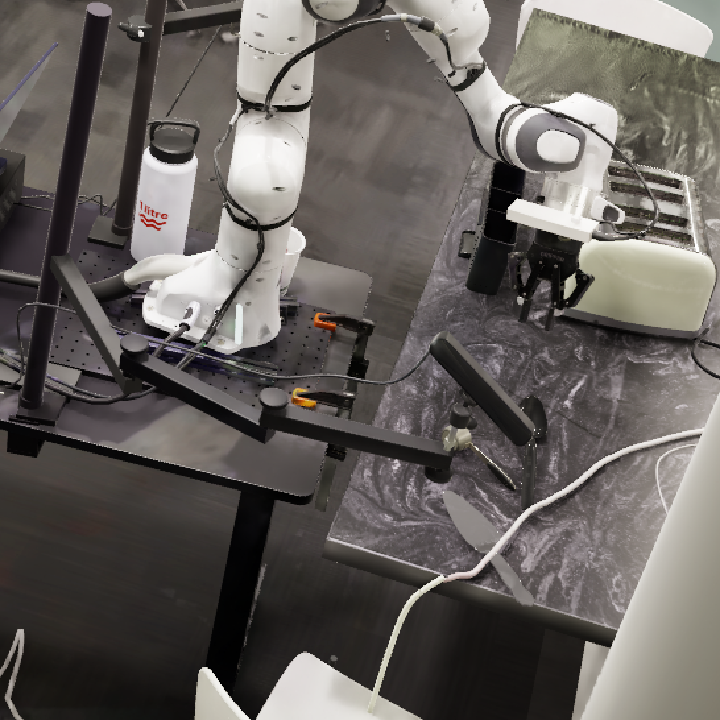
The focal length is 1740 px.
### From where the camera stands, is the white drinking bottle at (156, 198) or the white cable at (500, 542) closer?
the white cable

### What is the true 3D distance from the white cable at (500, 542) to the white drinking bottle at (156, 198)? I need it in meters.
roughly 0.87 meters

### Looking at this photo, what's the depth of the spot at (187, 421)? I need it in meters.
roughly 2.70 meters

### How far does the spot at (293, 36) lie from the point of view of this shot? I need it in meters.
roughly 2.46 meters

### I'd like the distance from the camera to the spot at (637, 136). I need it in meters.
roughly 3.50 meters

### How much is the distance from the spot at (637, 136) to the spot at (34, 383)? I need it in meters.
roughly 1.46 meters

